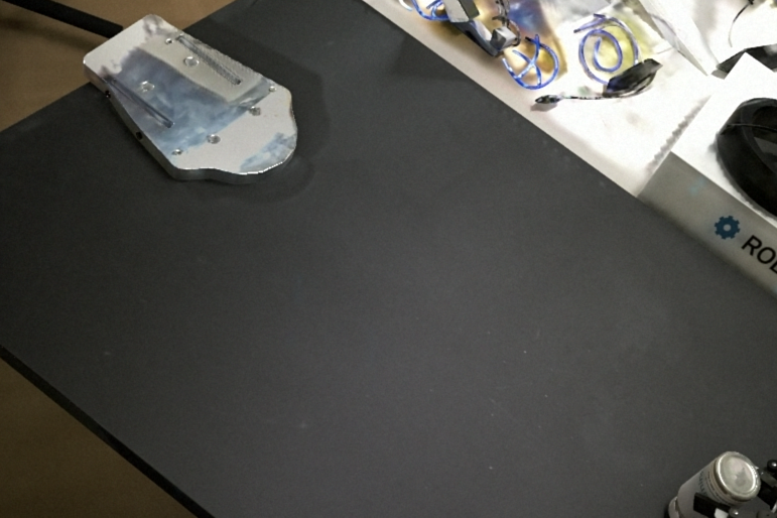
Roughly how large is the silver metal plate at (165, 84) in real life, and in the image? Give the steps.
Physical size ≈ 25.5 cm
Edges: (88, 53), (286, 164)
Apparent size = √((286 - 88)² + (164 - 53)²) = 227 px
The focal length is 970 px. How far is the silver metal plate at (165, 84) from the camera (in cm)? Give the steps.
Distance from the camera = focal length · physical size / apparent size = 970 · 25.5 / 227 = 109.0 cm
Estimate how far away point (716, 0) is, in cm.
178.5
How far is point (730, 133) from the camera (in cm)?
128.1
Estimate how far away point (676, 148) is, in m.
1.280
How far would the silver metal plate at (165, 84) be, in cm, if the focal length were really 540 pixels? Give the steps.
Distance from the camera = focal length · physical size / apparent size = 540 · 25.5 / 227 = 60.7 cm
